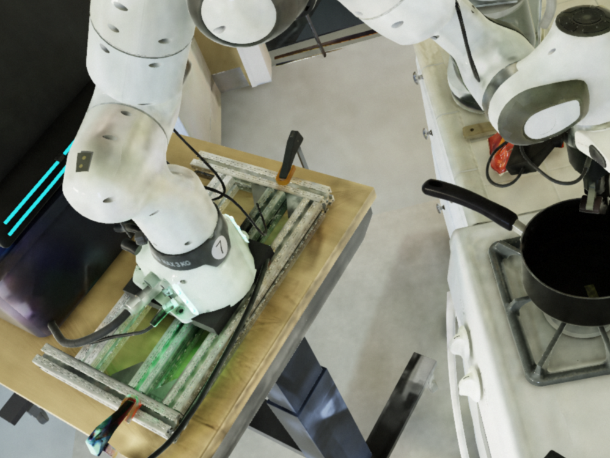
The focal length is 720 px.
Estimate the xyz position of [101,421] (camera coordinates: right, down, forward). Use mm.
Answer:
(-323, 305, 1139)

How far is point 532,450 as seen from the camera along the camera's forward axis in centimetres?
96.1

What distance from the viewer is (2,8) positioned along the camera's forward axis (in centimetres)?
109.3

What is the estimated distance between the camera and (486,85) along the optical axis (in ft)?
2.901

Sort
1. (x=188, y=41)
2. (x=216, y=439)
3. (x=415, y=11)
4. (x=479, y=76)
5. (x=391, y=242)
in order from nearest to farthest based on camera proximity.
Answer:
(x=415, y=11)
(x=188, y=41)
(x=479, y=76)
(x=216, y=439)
(x=391, y=242)

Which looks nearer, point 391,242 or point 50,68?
point 50,68

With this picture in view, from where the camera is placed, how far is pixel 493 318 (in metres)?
1.102

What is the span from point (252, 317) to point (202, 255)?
0.164 m

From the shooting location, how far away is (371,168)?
2638 mm

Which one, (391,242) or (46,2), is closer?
(46,2)

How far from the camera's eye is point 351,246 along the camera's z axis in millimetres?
1299

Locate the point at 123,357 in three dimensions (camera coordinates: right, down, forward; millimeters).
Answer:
(-304, 215, 1205)

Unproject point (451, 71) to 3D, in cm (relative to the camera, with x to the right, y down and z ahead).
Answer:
(28.5, -30.5, 139.5)

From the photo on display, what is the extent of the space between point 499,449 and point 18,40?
95.2cm

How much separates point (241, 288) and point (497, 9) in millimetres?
642

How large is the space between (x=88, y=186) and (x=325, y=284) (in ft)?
1.709

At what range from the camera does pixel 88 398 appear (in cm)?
117.2

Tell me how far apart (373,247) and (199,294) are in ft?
4.427

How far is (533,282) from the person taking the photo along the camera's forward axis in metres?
1.012

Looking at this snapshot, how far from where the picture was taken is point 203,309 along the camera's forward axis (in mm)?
1142

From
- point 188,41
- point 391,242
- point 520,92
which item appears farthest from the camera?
point 391,242

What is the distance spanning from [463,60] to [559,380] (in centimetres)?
46.5
